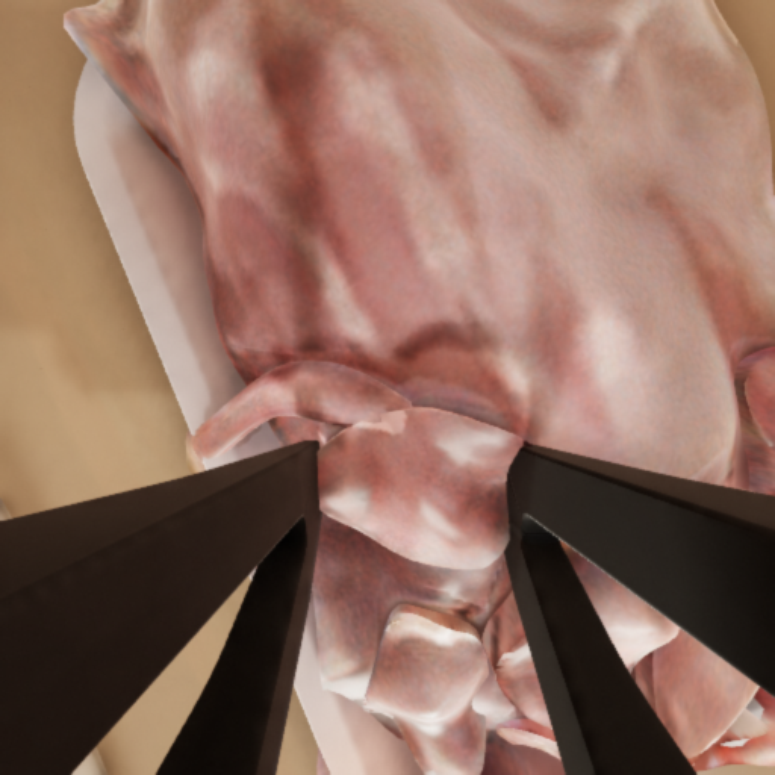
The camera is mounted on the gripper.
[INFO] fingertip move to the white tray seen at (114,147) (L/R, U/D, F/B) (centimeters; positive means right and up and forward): [-6.5, +6.1, +3.5]
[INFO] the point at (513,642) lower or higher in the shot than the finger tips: lower
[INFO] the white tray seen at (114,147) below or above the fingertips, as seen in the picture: above
